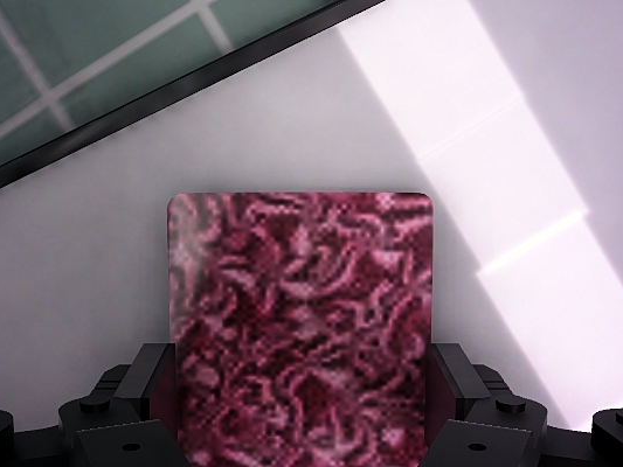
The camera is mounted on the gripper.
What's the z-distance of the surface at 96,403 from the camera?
about 14.6 cm

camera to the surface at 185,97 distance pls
about 18.5 cm

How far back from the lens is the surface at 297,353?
about 19.2 cm

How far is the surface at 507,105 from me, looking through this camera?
about 18.8 cm

